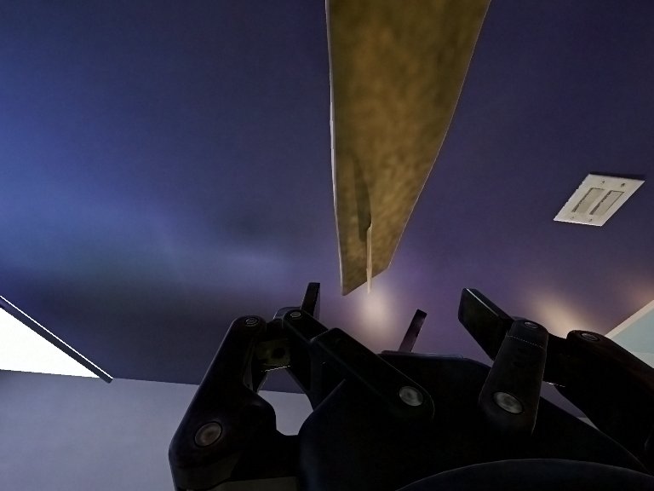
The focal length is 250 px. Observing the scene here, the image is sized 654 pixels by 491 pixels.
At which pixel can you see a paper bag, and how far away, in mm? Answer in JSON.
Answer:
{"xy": [379, 43], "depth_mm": 132}

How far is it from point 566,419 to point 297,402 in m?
1.521

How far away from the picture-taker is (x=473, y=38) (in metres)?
0.142

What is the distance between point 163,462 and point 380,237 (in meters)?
1.523

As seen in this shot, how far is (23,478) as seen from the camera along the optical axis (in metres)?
1.030

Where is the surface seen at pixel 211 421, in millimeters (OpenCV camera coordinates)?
(-29, 44, 62)

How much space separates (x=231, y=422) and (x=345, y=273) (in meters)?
0.188

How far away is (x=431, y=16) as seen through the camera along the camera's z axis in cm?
13.0

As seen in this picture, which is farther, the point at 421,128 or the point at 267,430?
the point at 421,128

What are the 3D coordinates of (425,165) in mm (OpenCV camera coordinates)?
(73, -59, 185)

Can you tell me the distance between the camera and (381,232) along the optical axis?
0.221m

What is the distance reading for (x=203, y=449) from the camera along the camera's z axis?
56 millimetres

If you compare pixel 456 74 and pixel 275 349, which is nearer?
pixel 275 349

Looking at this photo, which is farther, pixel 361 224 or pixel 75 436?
pixel 75 436

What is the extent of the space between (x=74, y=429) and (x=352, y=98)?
183.9 cm

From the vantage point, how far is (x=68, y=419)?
1194 mm

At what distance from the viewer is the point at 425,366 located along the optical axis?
85 mm

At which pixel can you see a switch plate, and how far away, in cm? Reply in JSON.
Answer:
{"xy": [608, 184], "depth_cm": 57.7}

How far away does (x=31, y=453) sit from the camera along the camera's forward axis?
1.092 metres
